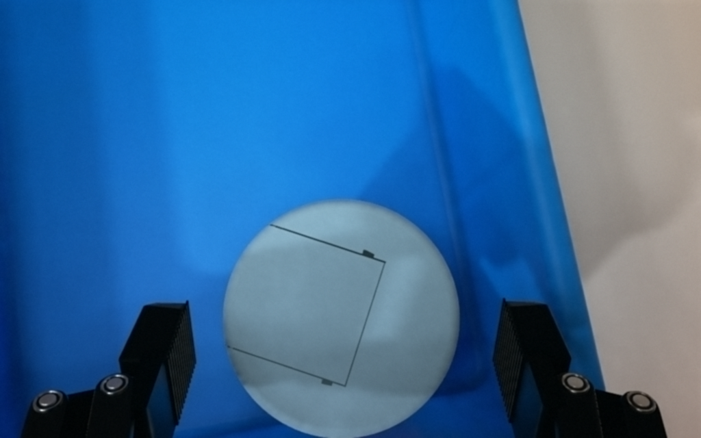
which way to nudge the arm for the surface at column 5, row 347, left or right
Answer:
Left!
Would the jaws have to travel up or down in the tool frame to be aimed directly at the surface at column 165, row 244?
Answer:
Shift down.
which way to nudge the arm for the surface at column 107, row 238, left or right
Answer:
Left!
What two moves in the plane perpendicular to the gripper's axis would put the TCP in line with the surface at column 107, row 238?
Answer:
Shift 7.9cm to the left and 2.7cm down.
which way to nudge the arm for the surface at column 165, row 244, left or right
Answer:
Left!
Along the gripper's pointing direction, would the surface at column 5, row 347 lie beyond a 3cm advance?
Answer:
Yep
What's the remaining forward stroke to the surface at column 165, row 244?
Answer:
Roughly 7.6cm ahead of the tips.
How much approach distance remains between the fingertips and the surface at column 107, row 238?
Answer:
That'd be 7.7cm.
